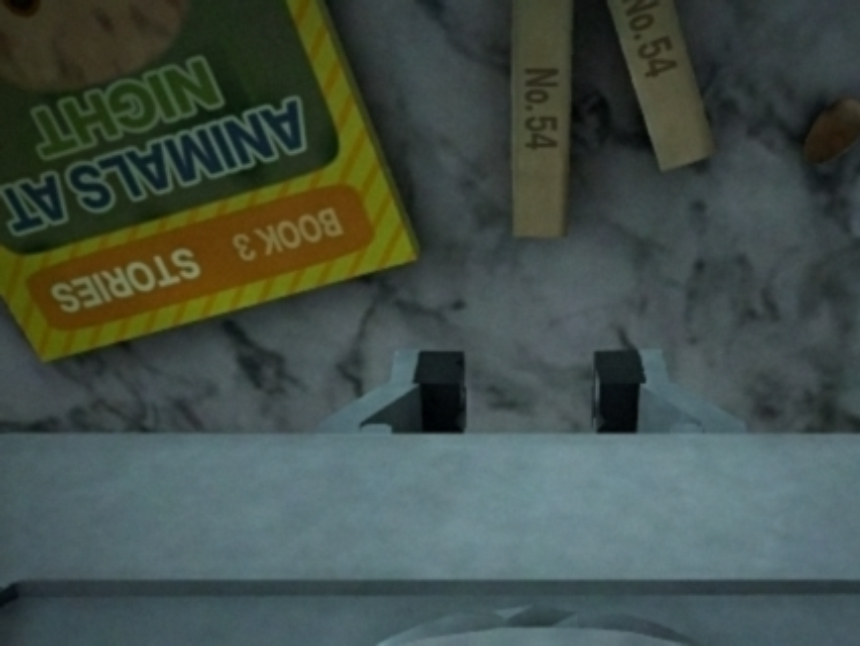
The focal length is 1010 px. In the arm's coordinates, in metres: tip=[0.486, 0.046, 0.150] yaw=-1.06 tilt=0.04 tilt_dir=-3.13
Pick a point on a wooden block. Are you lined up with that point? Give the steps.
Wooden block: at (548, 196)
Spot straight below the gripper: (531, 208)
Gap right in the picture ≈ 0.004 m
Gap up in the picture ≈ 0.014 m
Picture right, in the arm's axes = (cos(yaw), sin(yaw)) = (cos(-1.06), sin(-1.06)) = (0.489, -0.872)
Picture up, in the arm's axes = (-sin(yaw), cos(yaw)) = (0.872, 0.489)
Move = gap right × picture right + gap up × picture up = 0.004 × (0.489, -0.872) + 0.014 × (0.872, 0.489) = (0.014, 0.003) m
Goal = tip + move = (0.486, 0.046) + (0.014, 0.003) = (0.500, 0.049) m
Distance to move = √(0.014² + 0.003²) = 0.014 m
Lined up (within 0.02 m)? 0.014 < 0.02, so yes
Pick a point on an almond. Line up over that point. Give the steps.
Almond: at (820, 150)
Spot straight below the gripper: (531, 208)
Gap right in the picture ≈ 0.083 m
Gap up in the picture ≈ 0.021 m
Picture right, in the arm's axes = (cos(yaw), sin(yaw)) = (cos(-1.06), sin(-1.06)) = (0.489, -0.872)
Picture up, in the arm's axes = (-sin(yaw), cos(yaw)) = (0.872, 0.489)
Move = gap right × picture right + gap up × picture up = 0.083 × (0.489, -0.872) + 0.021 × (0.872, 0.489) = (0.059, -0.062) m
Goal = tip + move = (0.486, 0.046) + (0.059, -0.062) = (0.545, -0.016) m
Distance to move = √(0.059² + (-0.062)²) = 0.086 m
Lined up to begin with (within 0.02 m)? 0.086 ≥ 0.02, so no
